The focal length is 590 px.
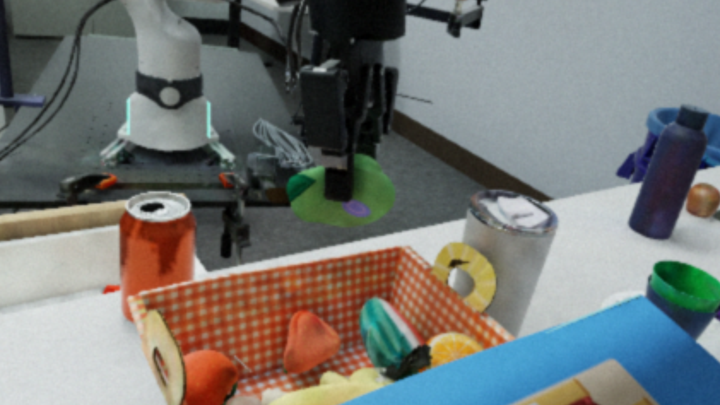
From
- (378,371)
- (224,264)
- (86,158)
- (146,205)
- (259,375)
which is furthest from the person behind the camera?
(224,264)

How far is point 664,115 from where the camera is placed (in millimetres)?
1990

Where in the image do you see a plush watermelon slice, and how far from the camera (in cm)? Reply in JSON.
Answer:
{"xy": [389, 347], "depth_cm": 53.2}

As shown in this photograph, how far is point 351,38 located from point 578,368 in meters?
0.265

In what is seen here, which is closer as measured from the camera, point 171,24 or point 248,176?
point 171,24

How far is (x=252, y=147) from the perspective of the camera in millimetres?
1388

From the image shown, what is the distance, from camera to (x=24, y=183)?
3.601 feet

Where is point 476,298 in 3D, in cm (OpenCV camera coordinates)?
(10.5, 8.6, 52.1)

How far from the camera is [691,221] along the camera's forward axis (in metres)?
1.023

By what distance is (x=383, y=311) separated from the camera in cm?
55.6

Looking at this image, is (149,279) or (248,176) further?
(248,176)

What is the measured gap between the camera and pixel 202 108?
1.221 meters

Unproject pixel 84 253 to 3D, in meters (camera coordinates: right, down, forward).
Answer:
(-0.377, 0.070, 0.873)

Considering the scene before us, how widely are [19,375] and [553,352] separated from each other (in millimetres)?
451

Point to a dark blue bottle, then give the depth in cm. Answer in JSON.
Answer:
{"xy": [657, 212], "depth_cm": 90.9}

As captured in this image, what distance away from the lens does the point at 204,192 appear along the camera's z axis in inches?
45.55

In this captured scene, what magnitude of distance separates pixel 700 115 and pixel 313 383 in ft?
2.303

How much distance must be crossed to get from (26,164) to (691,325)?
3.712 ft

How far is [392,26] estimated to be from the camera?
42.9 cm

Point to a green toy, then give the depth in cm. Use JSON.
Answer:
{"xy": [306, 190], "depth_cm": 47.4}
